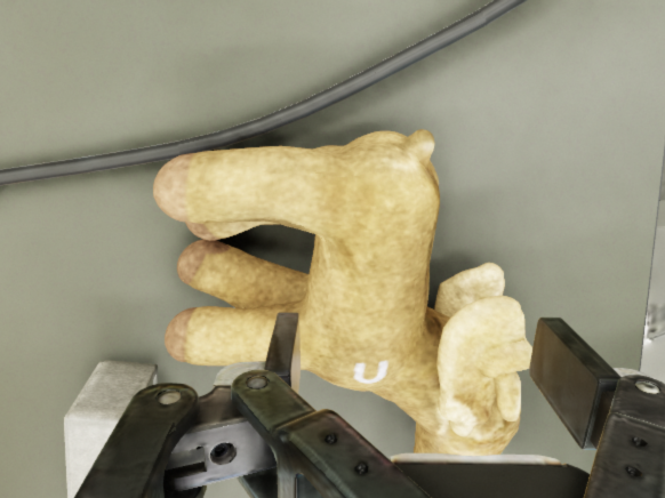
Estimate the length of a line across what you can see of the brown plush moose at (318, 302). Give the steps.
Physical size ≈ 14.8 cm
Edges: (178, 313), (503, 288)
Size in pixels = sqrt((503 - 178)^2 + (313 - 288)^2) = 326 px
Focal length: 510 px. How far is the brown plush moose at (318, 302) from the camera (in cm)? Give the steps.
Distance from the camera = focal length * physical size / size in pixels = 510 * 14.8 / 326 = 23.2 cm
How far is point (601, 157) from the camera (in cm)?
24.0
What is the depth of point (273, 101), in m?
0.226
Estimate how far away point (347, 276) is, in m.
0.201
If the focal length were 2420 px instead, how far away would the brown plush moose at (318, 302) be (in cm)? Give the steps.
Distance from the camera = focal length * physical size / size in pixels = 2420 * 14.8 / 326 = 109.9 cm
